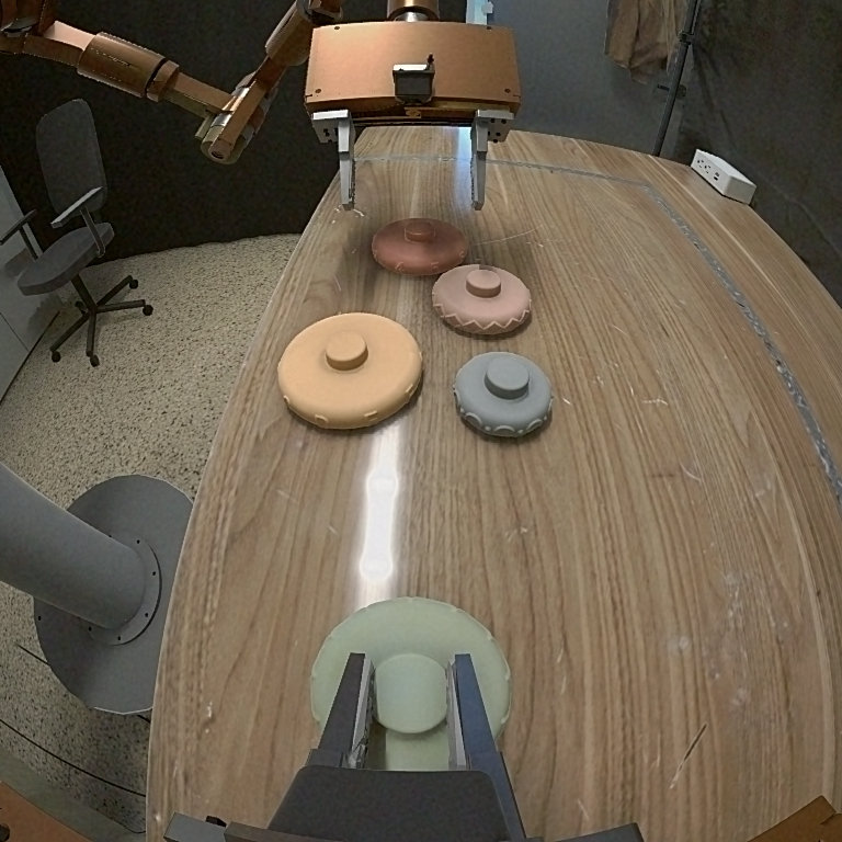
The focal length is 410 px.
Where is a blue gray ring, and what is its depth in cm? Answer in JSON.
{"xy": [504, 383], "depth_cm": 22.9}
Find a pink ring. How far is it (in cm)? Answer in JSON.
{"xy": [482, 302], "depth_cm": 28.6}
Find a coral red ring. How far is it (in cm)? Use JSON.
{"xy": [432, 254], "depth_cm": 32.2}
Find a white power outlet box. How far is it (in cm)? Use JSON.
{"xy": [726, 188], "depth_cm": 51.8}
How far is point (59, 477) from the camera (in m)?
1.16
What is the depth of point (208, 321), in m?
1.62
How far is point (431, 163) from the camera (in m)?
0.50
